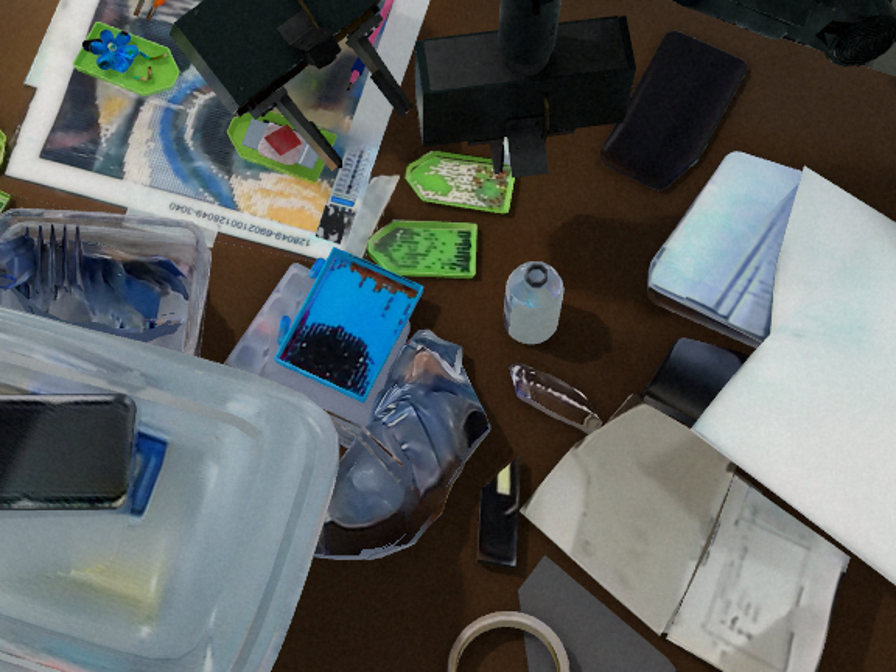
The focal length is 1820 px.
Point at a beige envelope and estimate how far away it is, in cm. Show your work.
Location: (637, 515)
Endpoints: (573, 446), (701, 553)
Size in pixels = √((701 - 573)² + (553 - 446)²) = 167 px
Actual size ≈ 13.0 cm
Distance from the camera = focal length × actual size / size in pixels = 1820 × 13.0 / 167 = 141.7 cm
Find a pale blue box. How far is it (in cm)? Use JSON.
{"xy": [693, 257], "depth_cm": 149.8}
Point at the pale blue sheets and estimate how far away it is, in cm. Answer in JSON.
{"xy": [735, 297], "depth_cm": 148.2}
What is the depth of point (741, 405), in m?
1.417
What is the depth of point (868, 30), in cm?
134.8
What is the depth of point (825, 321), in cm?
144.9
